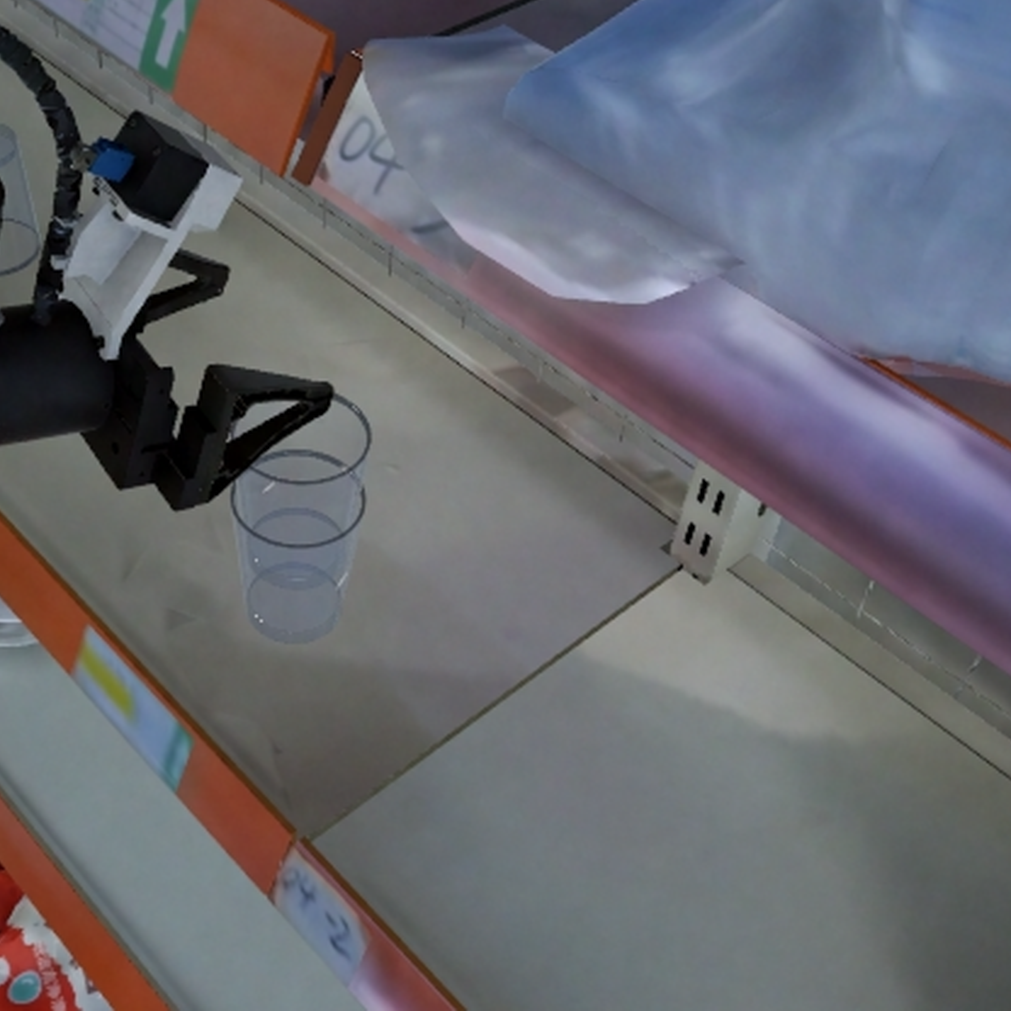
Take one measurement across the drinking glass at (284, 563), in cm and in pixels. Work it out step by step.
Physical span ~ 5.7 cm
Endpoints: (238, 561), (351, 566)
Span in pixels = sqrt((351 - 238)**2 + (566 - 561)**2) = 113 px
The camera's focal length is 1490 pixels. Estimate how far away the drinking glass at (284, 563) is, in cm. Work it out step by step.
Distance from the camera = focal length * physical span / span in pixels = 1490 * 5.7 / 113 = 75.2 cm
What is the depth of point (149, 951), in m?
1.054
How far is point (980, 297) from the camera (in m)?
0.297
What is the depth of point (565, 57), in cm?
35.4
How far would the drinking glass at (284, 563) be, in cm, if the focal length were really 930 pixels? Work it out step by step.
Distance from the camera = focal length * physical span / span in pixels = 930 * 5.7 / 113 = 46.9 cm
